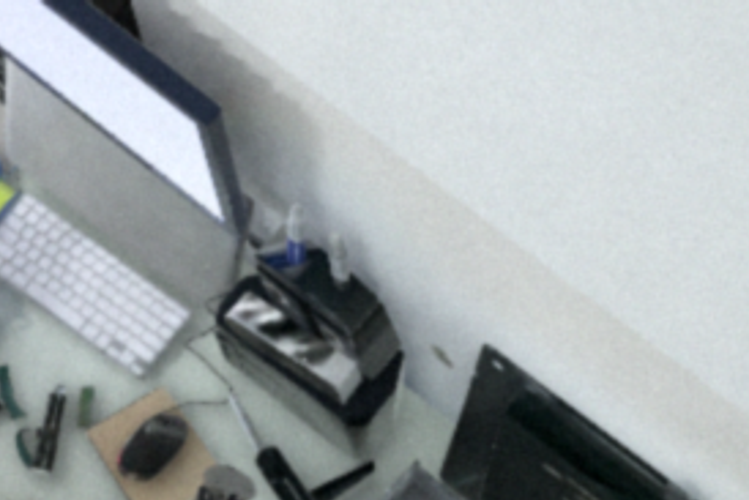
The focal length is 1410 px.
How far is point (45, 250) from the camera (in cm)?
187.0
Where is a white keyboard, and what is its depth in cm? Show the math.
Pixel: (107, 296)
Edges: (57, 319), (106, 251)
Apparent span = √((106 - 57)² + (319 - 251)²) = 84 px
Actual span ≈ 11.1 cm
Depth = focal length × actual span / apparent span = 1410 × 11.1 / 84 = 186.3 cm
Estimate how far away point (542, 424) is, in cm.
156.3
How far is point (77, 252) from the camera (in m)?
1.87
